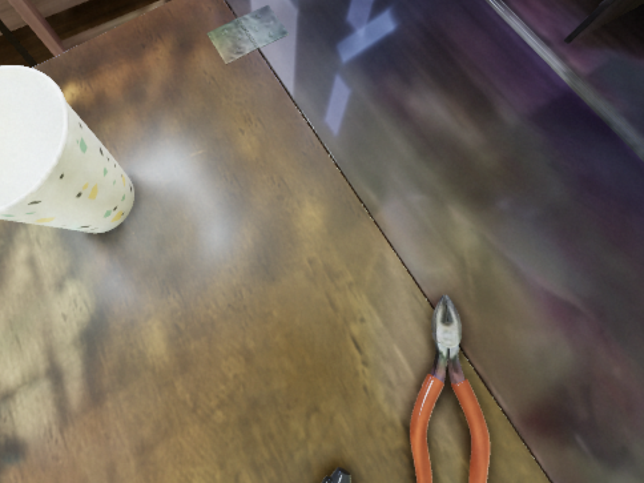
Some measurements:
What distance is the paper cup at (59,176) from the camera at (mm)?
160 mm.
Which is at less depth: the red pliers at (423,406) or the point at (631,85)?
The red pliers at (423,406).
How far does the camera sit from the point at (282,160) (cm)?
28.3 cm.
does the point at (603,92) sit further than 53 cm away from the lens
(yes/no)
No.
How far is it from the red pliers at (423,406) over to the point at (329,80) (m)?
0.268 m.
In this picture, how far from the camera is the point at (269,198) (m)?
0.275 m.
